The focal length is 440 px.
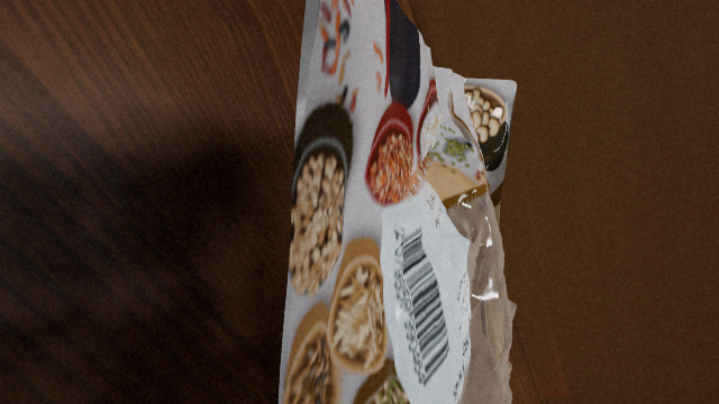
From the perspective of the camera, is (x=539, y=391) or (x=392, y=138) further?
(x=539, y=391)

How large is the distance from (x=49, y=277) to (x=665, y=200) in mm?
380

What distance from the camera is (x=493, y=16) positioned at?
0.32 metres

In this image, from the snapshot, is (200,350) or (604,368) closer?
(200,350)

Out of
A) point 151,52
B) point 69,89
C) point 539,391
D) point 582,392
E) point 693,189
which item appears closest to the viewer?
point 69,89

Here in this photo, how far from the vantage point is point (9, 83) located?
15.7 centimetres

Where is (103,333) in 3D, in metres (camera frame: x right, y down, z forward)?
(-0.104, 0.054, 0.181)

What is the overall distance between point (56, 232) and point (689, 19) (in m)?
0.34

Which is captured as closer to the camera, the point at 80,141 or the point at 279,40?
the point at 80,141

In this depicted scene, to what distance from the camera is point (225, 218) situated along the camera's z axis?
0.22 meters

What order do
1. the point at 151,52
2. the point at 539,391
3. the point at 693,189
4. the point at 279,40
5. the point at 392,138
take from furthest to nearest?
the point at 539,391
the point at 693,189
the point at 279,40
the point at 151,52
the point at 392,138

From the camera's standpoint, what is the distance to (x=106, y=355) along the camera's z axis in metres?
0.18

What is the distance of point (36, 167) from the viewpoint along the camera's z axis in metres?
0.16

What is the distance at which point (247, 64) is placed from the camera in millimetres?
233

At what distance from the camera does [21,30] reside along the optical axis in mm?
160

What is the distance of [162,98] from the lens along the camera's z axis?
19.9 cm

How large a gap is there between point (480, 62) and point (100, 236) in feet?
0.93

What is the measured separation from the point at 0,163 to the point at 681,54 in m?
0.35

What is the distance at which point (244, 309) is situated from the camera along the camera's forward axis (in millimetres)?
231

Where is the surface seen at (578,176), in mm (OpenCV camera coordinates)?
(175, -20, 356)

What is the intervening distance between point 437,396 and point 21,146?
16.9cm

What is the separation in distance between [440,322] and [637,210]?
13.34 inches

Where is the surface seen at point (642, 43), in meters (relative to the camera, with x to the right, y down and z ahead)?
(0.176, -0.099, 0.277)
